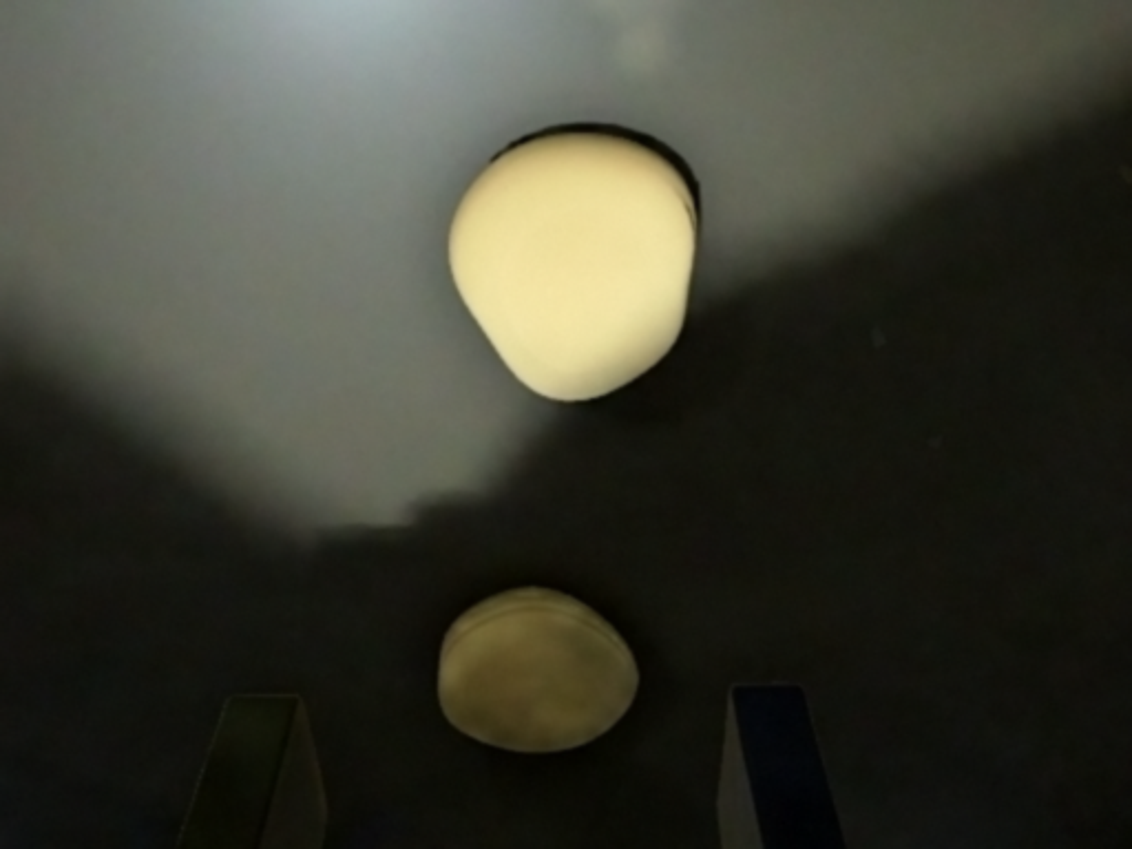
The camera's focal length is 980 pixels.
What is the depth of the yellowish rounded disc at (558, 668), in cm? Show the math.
Actual span ≈ 2.3 cm
Edge pixels: (440, 668), (636, 668)
Span in the image = 636 - 440 = 196 px
Distance = focal length * actual span / span in the image = 980 * 2.3 / 196 = 11.5 cm
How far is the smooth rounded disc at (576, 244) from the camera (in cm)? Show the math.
Actual span ≈ 2.4 cm
Edge pixels: (512, 148), (656, 364)
Span in the image = sqrt((656 - 512)^2 + (364 - 148)^2) = 260 px
Distance = focal length * actual span / span in the image = 980 * 2.4 / 260 = 9.0 cm
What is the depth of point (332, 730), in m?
0.132
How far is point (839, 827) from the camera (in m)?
0.085
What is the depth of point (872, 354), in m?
0.100
